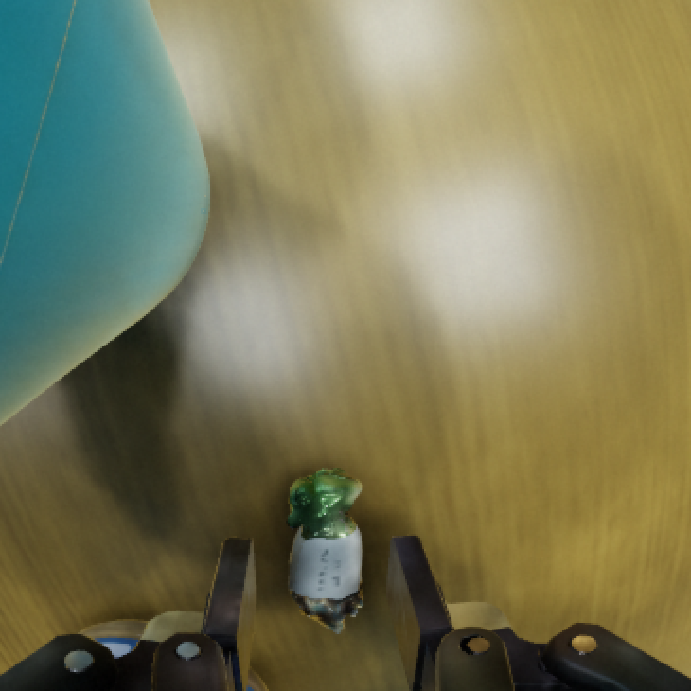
- which one closer to camera, the spot at pixel (212, 63) or the spot at pixel (538, 580)?
= spot at pixel (212, 63)
- Estimate the camera's range to the spot at pixel (654, 311). In millimetres, please.
= 120
- how far is the spot at pixel (654, 311) from the small wrapped mint near (320, 493) in real life
In millimetres, please.
= 110
- The small wrapped mint near (320, 493) is how far from the camera? In millimetres, please.
= 109
- Depth to the spot at pixel (623, 220), please. In millimetres, please.
= 114
- Depth reading at the spot at pixel (582, 489)? In millimetres, please.
= 128
- Along the viewing direction, how far away is the spot at pixel (118, 387)? In millimetres, please.
= 109
- Quick one: depth of the spot at pixel (307, 370)? In millimetres, please.
= 113
